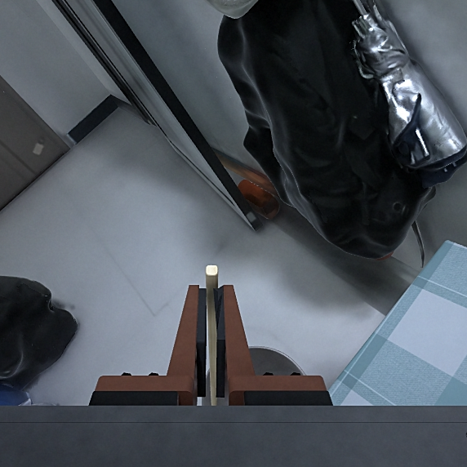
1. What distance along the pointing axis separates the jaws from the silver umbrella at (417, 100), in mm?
368 mm along the approach axis.
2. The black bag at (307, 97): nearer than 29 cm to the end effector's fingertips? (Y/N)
N
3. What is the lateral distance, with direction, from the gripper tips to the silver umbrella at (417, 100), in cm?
Around 24.0 cm to the right.
